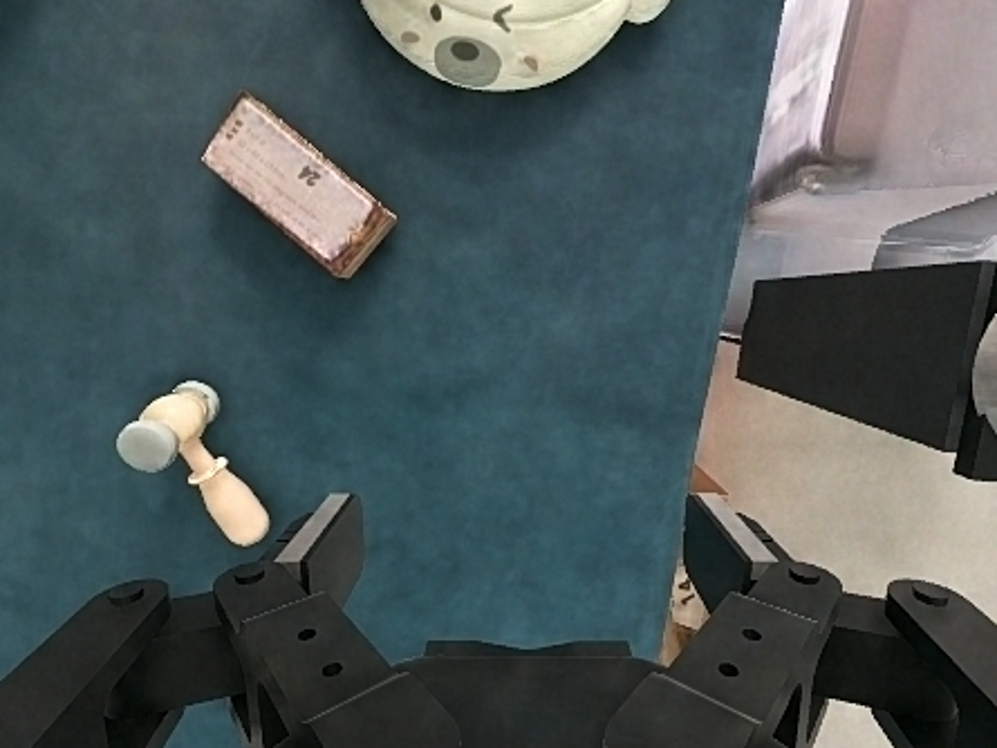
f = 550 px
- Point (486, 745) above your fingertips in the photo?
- No.
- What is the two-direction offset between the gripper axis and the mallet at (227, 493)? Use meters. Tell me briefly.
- You'd move 0.202m left and 0.085m down.
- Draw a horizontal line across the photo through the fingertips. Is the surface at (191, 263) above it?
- Yes.
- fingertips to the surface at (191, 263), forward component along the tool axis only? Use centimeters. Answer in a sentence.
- The surface at (191, 263) lies ahead of the gripper tips, along the gripper axis, by 26.1cm.
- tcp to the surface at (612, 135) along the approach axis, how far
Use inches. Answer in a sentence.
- Ignoring sideways offset, the surface at (612, 135) is ahead of the fingertips along the approach axis by 10.4in.
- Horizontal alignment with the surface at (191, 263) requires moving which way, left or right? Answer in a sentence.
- In this image, the surface at (191, 263) sits on the gripper's left.
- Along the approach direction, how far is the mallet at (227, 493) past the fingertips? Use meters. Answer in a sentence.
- The forward offset of the mallet at (227, 493) from the gripper's fingertips along the gripper's axis is 0.219m.
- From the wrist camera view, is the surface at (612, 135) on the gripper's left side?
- No.
